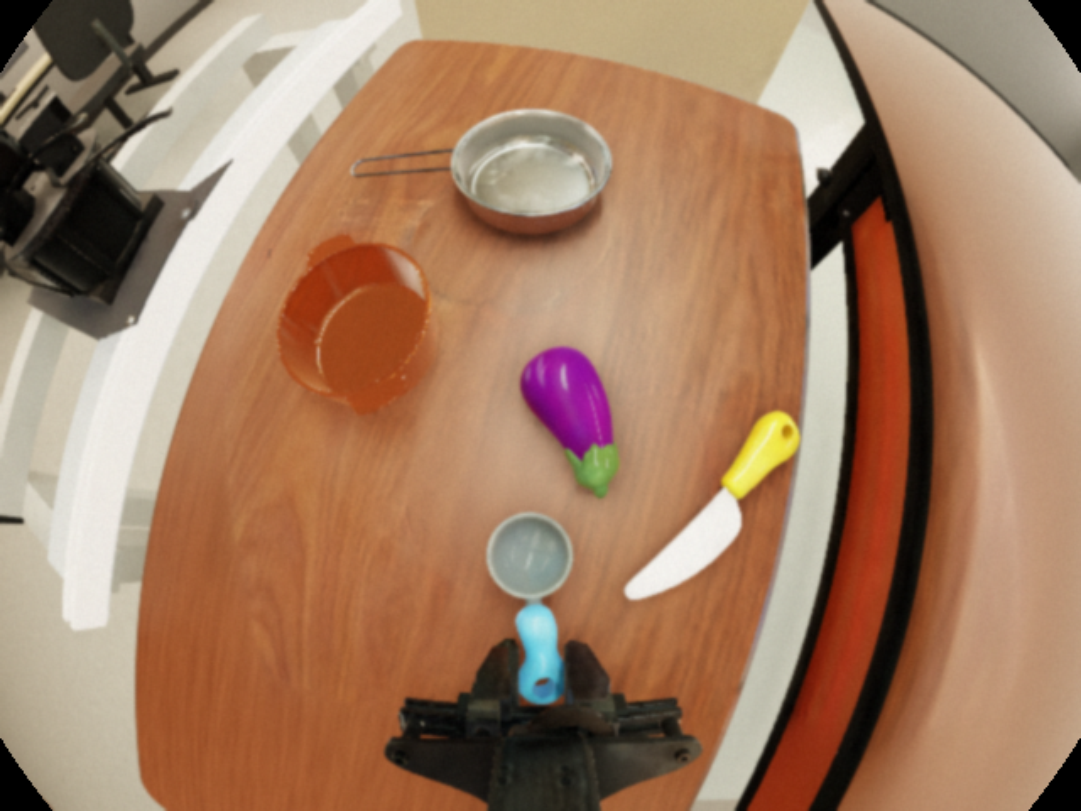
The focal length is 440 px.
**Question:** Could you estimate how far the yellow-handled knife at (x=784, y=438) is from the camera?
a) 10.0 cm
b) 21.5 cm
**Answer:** b

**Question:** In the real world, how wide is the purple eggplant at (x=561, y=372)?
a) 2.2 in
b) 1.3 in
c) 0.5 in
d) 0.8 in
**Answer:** b

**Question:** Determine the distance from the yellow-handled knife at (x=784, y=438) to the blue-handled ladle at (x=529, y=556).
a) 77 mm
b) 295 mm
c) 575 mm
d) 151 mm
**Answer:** d

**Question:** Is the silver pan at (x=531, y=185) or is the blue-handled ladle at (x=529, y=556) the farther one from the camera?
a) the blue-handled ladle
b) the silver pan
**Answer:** b

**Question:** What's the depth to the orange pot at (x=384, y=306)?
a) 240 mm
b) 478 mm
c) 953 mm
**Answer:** a

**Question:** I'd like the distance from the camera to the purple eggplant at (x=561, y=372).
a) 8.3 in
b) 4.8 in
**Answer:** a

